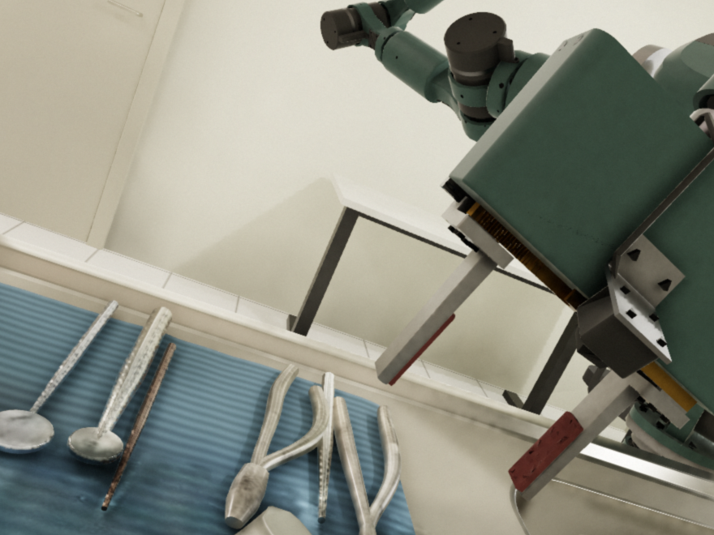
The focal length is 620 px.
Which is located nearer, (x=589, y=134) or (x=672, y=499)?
(x=589, y=134)

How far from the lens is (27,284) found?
35.6 cm

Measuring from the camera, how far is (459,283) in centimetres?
25.3

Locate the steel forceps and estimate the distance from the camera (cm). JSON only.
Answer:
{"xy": [252, 488], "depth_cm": 24.8}

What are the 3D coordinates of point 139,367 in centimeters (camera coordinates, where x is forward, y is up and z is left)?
(29.4, -4.7, 10.2)

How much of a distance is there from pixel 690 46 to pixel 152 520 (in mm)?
602

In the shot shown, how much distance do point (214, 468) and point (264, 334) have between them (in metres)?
0.150

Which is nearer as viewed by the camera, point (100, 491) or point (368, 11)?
point (100, 491)

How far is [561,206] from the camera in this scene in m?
0.235

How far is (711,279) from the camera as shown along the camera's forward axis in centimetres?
24.3

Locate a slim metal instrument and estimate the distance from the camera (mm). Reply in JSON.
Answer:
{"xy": [324, 461], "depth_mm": 290}

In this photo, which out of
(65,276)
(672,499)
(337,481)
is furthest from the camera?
(672,499)

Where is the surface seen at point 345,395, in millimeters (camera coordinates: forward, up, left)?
(378, -78, 7)

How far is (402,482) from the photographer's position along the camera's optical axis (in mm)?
317

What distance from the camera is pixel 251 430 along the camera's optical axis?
302mm

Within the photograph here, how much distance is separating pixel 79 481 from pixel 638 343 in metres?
0.204

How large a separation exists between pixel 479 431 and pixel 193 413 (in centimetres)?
20.2

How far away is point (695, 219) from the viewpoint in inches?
9.35

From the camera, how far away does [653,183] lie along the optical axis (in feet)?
0.768
